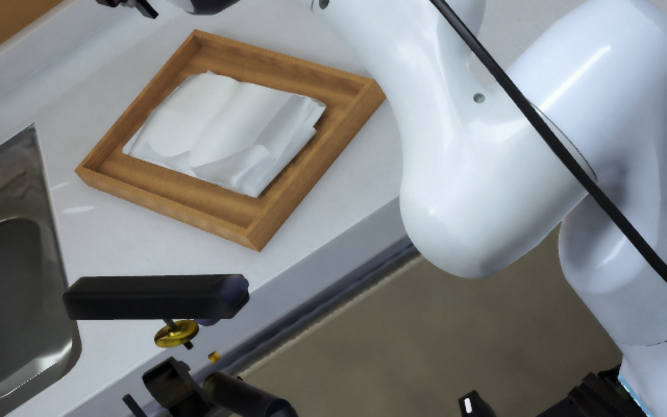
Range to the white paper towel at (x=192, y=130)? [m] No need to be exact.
2.8 metres
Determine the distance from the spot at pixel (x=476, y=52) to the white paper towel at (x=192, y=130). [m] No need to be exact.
0.9 metres
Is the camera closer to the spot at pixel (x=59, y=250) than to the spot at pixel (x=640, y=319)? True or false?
false
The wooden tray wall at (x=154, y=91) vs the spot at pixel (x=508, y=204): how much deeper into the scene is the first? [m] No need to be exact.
1.0 metres
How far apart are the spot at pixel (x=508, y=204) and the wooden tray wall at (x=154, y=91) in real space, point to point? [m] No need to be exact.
1.0 metres
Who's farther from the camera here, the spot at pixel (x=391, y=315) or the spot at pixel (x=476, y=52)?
the spot at pixel (x=391, y=315)
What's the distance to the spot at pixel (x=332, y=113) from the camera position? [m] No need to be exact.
2.7 metres
